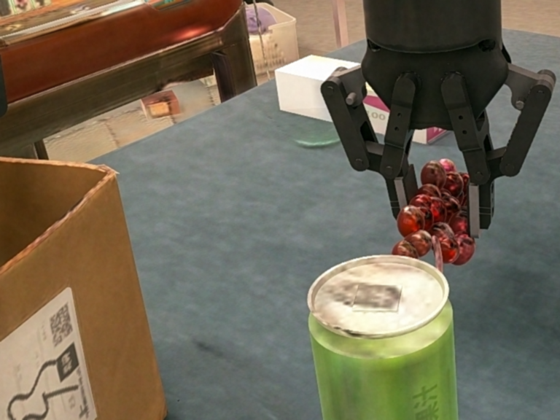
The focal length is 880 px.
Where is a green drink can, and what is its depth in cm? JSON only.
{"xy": [410, 346], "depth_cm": 33.4}
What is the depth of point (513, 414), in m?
0.489
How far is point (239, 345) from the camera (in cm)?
56.7
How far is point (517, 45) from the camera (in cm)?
105.2
